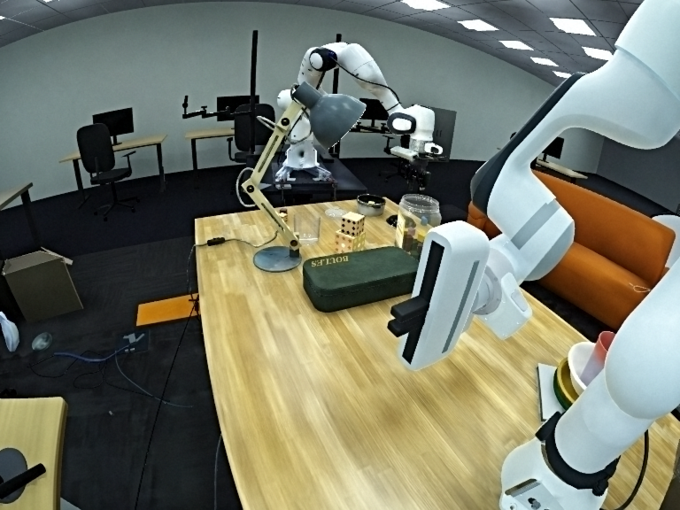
In the comparison between the dark green case seen at 325,279 and the clear container seen at 309,224, the closer to the camera is the dark green case.
Behind the desk lamp seen at 339,114, at a greater camera distance, sits the puzzle cube seen at 351,219, by 0.264m.
Measured from the camera, point 169,337 sits behind point 560,328 by 0.829m.
The distance between the lens and point 358,247 is 0.967m.
In camera coordinates, point 205,370 has a depth of 1.370m.
In this image, the depth of point 349,300 is roughly 0.730m.
The picture puts point 237,442 at a depth of 0.418m.
Measured from the camera, point 205,402 is 1.208m away.
